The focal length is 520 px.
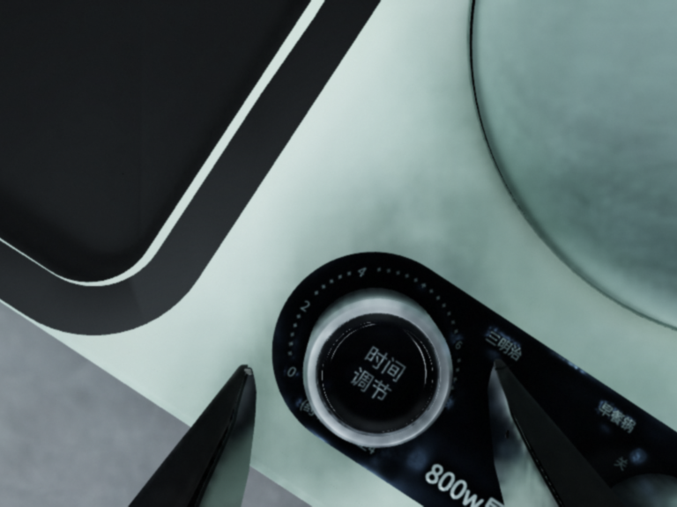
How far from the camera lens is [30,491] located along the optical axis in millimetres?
193

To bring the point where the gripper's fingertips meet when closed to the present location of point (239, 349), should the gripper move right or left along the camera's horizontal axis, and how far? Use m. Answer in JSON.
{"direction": "left", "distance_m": 0.032}

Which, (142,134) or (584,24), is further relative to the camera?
(142,134)

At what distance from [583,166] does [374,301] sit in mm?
49

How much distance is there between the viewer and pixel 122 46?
0.143 meters

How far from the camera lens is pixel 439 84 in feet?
0.428

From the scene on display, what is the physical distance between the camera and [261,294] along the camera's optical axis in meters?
0.133

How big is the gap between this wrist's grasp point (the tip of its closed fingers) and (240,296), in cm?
4.1

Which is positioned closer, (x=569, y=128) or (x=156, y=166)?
(x=569, y=128)

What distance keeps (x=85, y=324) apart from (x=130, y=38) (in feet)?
0.253

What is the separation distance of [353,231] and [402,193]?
16 mm

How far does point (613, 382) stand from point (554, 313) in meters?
0.023

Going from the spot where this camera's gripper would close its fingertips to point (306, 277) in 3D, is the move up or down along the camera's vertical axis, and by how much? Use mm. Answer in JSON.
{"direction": "up", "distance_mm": 23}

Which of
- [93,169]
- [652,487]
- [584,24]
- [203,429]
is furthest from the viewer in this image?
[93,169]

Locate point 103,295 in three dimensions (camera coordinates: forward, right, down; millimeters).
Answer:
(134, -59, 11)

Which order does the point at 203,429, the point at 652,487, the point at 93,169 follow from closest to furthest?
the point at 203,429 → the point at 652,487 → the point at 93,169

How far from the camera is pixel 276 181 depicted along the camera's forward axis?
0.132 meters

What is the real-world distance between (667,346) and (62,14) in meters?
0.182

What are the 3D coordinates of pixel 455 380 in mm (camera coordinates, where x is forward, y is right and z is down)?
(131, 30, 32)

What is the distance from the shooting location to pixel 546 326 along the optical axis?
5.13 inches

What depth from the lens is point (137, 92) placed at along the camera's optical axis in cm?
14.3

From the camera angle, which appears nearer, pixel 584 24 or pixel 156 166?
pixel 584 24

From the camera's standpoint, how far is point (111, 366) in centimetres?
13.4

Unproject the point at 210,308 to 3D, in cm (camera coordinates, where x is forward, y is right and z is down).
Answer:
(13.3, -3.2, 1.4)

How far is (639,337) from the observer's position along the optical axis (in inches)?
5.10

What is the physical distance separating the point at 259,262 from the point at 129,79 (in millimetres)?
62

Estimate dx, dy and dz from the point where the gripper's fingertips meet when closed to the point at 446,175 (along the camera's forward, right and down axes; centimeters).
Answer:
(1.6, 2.0, -4.8)
